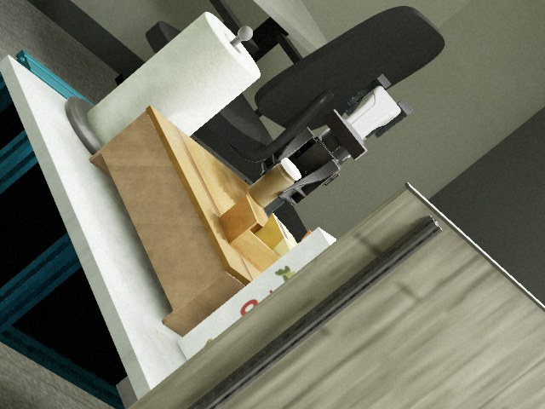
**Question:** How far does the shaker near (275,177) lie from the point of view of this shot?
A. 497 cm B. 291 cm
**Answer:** B

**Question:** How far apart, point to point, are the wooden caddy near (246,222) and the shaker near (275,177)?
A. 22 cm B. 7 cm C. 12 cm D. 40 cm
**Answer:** A

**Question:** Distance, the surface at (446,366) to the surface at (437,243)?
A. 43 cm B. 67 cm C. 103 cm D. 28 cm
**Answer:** D

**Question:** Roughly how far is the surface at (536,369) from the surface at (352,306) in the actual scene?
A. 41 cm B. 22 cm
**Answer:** A

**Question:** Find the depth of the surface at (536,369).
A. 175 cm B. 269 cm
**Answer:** B

